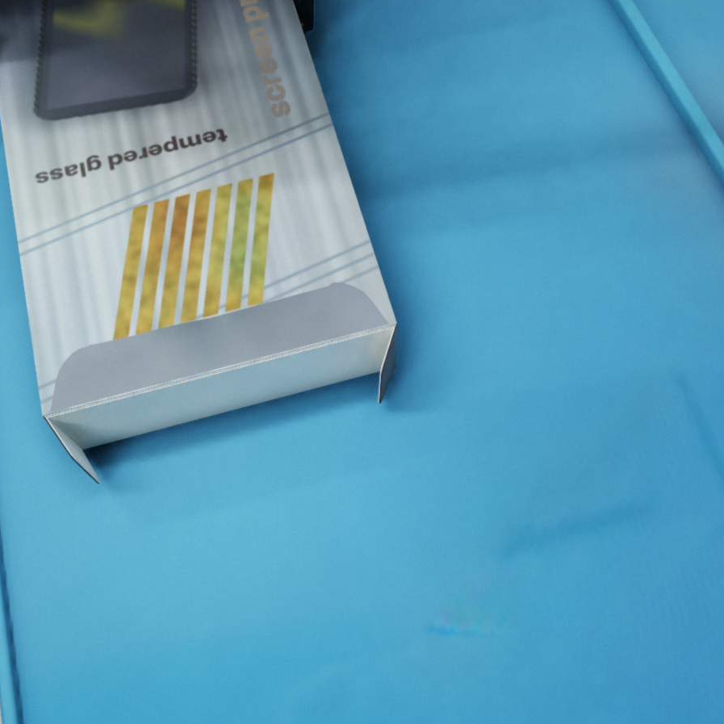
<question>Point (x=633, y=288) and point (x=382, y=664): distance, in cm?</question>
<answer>about 11.4 cm</answer>
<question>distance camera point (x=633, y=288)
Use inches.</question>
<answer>about 8.9 in</answer>
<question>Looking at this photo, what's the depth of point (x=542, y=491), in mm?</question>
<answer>about 206 mm</answer>
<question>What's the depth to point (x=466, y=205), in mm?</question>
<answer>about 237 mm</answer>
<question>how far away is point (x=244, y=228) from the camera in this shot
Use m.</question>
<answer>about 0.207 m</answer>
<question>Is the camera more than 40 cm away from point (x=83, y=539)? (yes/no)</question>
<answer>no</answer>
